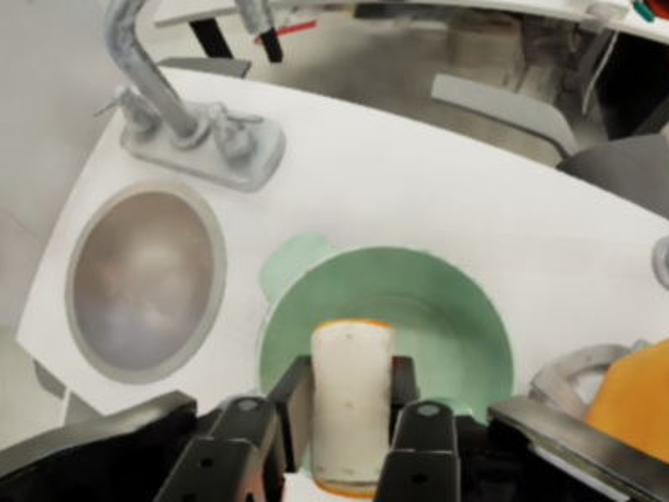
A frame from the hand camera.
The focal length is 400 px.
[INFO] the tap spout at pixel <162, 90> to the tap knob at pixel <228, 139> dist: 59 millimetres
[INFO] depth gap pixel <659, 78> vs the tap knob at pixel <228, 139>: 540 millimetres
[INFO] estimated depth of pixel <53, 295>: 303 millimetres
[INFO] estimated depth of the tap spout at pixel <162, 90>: 240 millimetres
